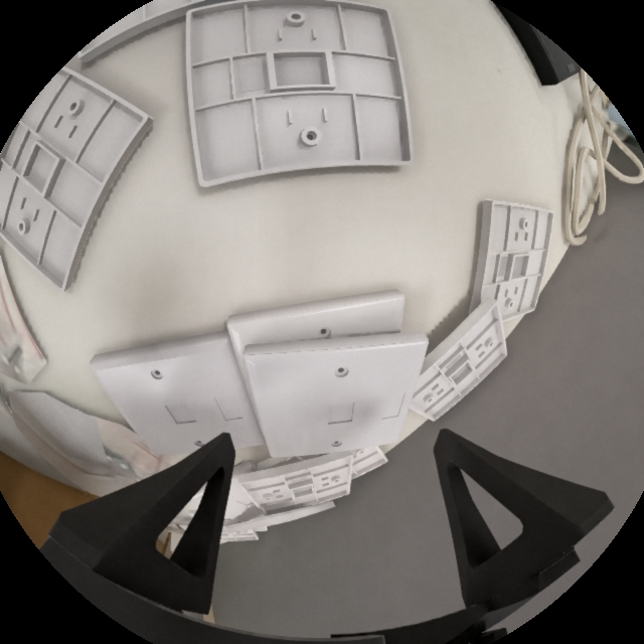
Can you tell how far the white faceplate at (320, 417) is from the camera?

5.1 inches.

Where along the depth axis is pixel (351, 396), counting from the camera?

4.9 inches.

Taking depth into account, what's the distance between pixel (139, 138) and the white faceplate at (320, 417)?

6.2 inches.

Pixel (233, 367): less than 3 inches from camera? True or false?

False.

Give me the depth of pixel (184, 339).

4.3 inches.

